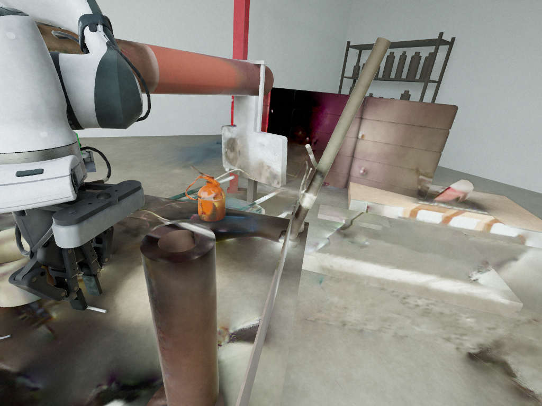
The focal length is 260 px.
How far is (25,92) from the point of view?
25.0cm

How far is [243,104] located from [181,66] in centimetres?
40.9

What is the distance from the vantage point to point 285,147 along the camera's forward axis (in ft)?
3.74

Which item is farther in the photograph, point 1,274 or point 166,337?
point 1,274

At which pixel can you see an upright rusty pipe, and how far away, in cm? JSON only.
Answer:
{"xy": [175, 313], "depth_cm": 19.5}

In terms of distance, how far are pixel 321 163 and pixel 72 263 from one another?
435mm

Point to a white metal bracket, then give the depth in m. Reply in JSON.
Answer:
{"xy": [269, 158], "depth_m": 1.174}

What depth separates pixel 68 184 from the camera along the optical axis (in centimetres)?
26.0

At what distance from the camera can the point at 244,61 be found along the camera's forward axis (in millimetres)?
1102

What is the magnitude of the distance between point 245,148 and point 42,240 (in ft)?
3.25

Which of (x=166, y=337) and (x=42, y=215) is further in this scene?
(x=42, y=215)

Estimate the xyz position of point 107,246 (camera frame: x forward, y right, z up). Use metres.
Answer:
(0.404, -0.254, -0.068)

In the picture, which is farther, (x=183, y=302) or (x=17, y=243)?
(x=17, y=243)

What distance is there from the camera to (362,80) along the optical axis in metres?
0.46

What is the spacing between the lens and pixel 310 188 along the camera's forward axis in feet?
1.78

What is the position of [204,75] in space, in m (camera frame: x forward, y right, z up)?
(0.853, -0.220, 0.419)

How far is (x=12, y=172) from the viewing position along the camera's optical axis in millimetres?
256

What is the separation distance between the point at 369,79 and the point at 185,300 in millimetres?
462

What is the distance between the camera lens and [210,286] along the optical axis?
205mm
